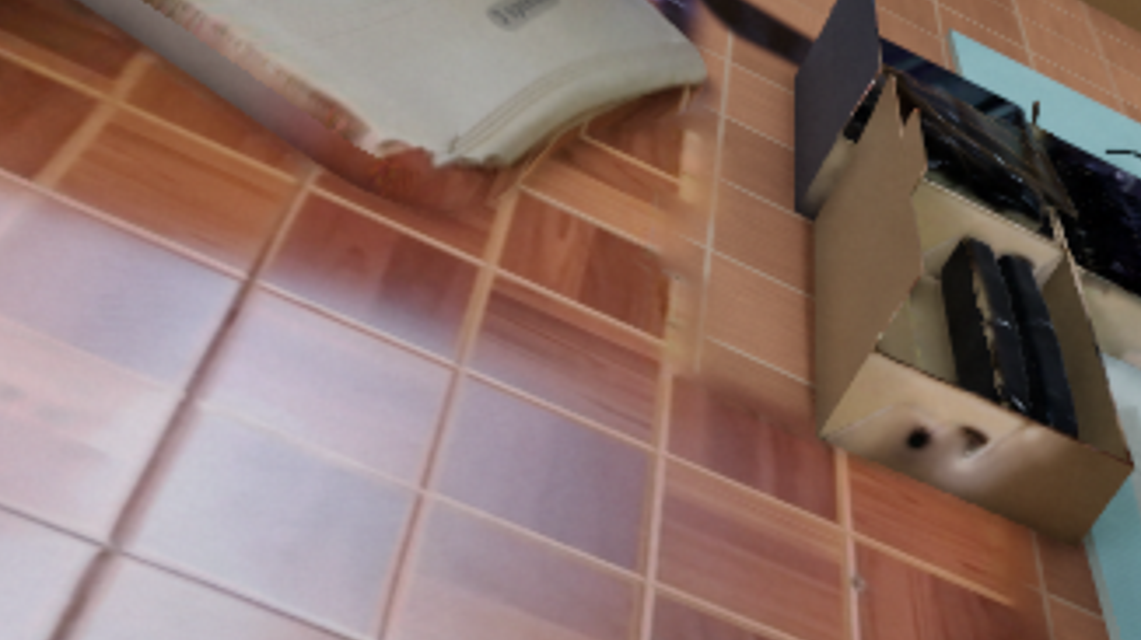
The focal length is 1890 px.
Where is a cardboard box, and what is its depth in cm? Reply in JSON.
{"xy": [915, 393], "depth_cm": 95.6}
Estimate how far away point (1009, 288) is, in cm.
116.0
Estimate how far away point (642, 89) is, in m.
1.162
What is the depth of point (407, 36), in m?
0.979
